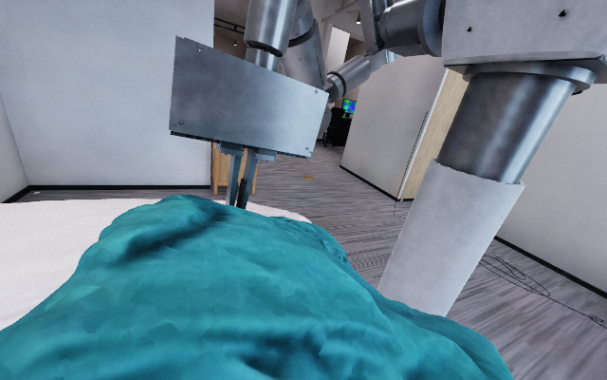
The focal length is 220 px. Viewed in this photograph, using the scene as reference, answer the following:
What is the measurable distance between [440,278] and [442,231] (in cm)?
10.5

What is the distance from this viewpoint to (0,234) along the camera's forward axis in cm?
38.4

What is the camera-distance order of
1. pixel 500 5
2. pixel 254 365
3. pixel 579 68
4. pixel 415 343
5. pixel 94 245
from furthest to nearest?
1. pixel 500 5
2. pixel 579 68
3. pixel 415 343
4. pixel 94 245
5. pixel 254 365

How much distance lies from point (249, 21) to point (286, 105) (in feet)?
0.281

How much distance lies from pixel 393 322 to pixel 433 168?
0.362 m

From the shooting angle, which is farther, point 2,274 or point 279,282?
point 2,274

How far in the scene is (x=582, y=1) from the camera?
0.252 metres

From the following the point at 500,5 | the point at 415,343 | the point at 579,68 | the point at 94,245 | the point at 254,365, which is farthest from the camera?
the point at 500,5

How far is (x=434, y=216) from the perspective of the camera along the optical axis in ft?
1.405

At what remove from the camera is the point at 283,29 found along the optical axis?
22.0 cm

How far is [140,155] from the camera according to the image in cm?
178.5

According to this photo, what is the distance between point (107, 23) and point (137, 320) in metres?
2.106

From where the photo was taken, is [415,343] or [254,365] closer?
[254,365]

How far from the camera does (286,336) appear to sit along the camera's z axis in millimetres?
119

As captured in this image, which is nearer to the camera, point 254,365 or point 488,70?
point 254,365

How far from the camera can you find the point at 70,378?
82 millimetres

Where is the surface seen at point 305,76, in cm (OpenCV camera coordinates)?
(0.4, -18.1, 34.8)

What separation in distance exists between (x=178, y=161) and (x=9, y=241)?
5.559ft

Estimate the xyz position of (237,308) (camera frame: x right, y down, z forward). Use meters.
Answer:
(-0.035, 0.063, 0.116)

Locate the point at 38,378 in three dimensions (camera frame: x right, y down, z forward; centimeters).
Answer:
(-9.6, 6.8, 7.9)

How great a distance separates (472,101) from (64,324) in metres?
0.532

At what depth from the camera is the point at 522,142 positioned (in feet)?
1.138

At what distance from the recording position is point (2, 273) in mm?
321
